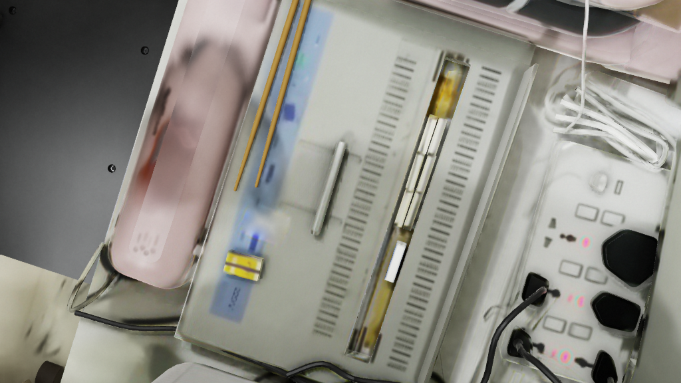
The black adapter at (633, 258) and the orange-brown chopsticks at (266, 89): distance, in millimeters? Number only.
382
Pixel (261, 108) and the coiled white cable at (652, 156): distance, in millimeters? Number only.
371
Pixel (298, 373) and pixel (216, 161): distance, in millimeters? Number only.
220
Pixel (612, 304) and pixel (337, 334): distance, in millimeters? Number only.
263
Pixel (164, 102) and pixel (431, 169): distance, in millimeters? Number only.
267
